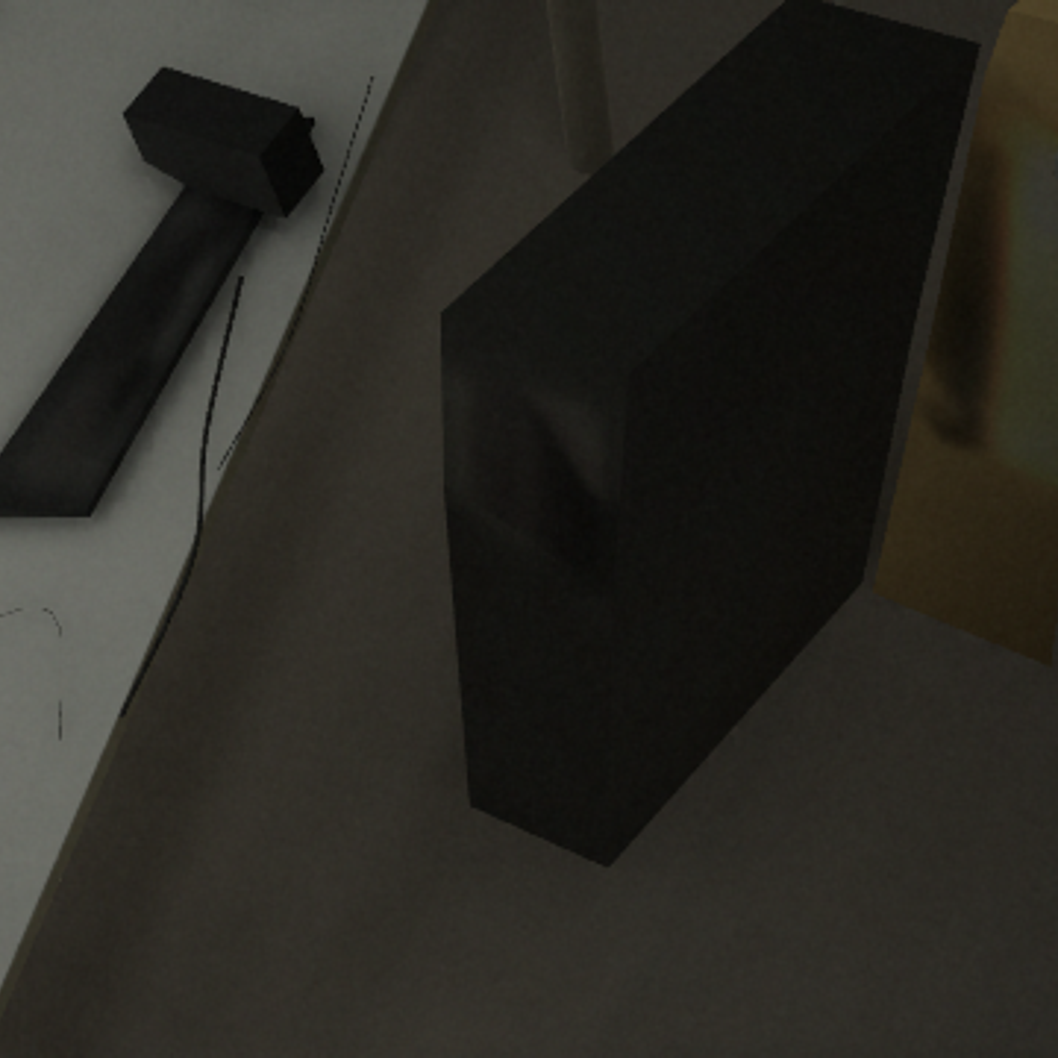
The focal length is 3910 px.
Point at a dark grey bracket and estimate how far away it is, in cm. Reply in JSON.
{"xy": [127, 362], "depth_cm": 228.2}
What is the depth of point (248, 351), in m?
2.286
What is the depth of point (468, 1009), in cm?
285.3
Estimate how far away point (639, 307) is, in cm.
207.0
